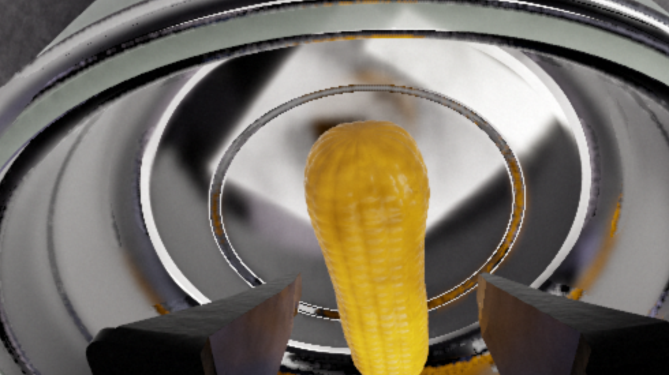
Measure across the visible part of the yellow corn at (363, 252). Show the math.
True size ≈ 3.2 cm
Opposite edges: (325, 257), (424, 246)
Apparent size = √((424 - 325)² + (257 - 246)²) = 100 px
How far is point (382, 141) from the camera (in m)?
0.14
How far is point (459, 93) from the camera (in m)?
0.16
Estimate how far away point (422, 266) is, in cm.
16.5
